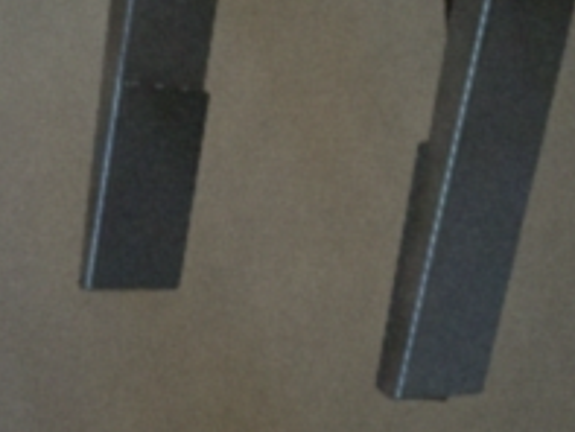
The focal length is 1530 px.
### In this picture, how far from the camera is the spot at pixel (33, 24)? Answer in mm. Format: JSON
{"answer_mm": 672}

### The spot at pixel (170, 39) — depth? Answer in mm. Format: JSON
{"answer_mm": 380}

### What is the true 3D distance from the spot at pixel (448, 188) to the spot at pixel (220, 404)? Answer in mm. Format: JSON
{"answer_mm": 535}

